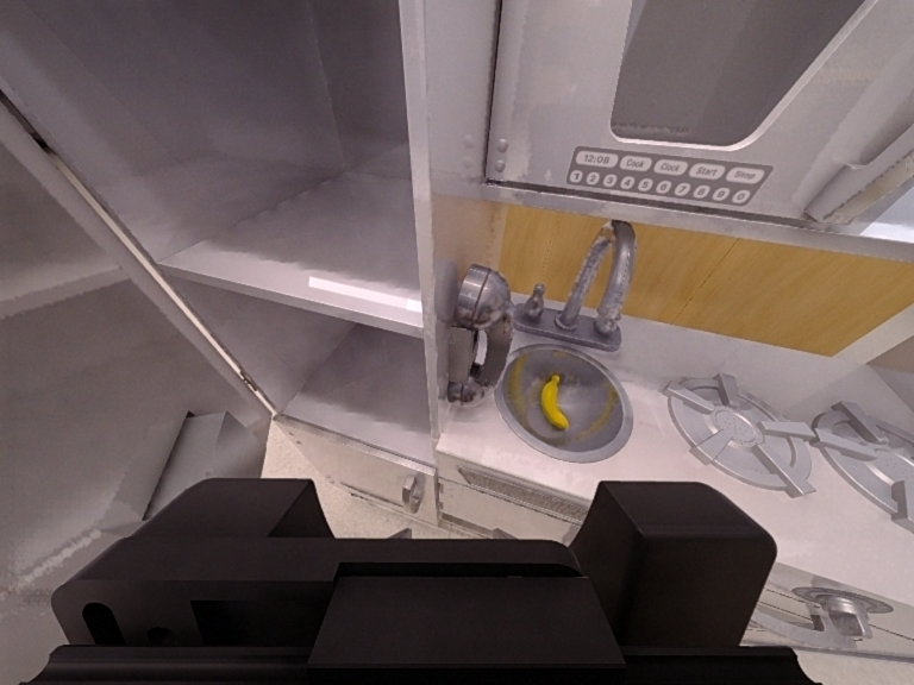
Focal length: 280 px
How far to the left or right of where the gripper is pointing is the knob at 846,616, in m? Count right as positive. 0.329
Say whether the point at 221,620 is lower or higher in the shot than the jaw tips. lower
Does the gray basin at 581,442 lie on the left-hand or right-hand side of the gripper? right
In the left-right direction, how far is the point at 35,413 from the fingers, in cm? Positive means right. -21.3
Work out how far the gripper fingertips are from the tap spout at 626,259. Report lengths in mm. 242
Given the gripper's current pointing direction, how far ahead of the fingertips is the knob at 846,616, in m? 0.056
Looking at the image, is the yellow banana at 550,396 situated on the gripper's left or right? right
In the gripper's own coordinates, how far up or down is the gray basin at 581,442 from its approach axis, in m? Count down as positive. 0.077
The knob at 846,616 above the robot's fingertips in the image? no
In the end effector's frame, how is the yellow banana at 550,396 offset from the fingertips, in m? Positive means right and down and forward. 0.129, 0.040, 0.233
